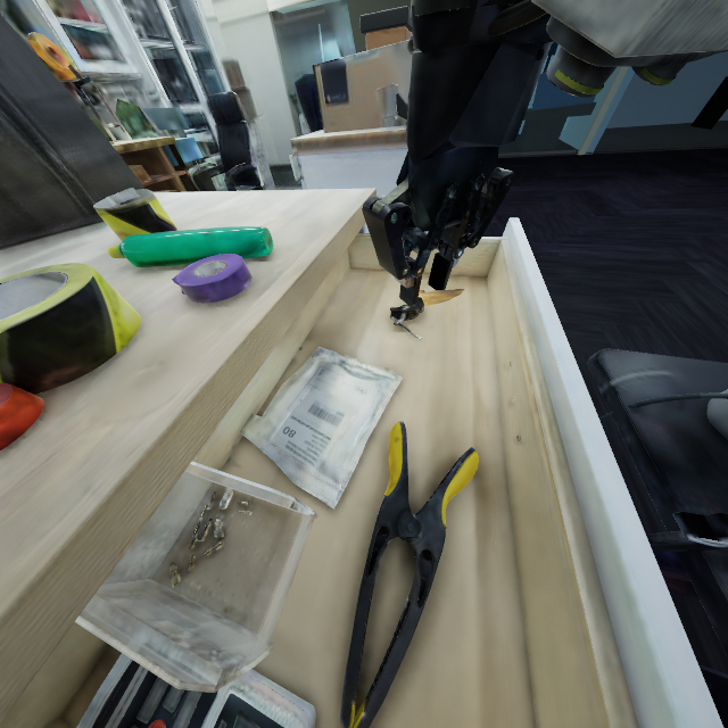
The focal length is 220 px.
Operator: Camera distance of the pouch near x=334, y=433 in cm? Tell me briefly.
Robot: 27.9 centimetres, roughly.
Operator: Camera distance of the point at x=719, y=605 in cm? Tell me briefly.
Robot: 14.0 centimetres, roughly.
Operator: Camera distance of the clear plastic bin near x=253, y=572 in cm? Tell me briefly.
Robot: 20.7 centimetres, roughly.
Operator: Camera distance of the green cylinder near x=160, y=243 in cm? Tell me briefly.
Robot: 28.4 centimetres, roughly.
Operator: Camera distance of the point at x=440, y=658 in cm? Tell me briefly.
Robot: 17.0 centimetres, roughly.
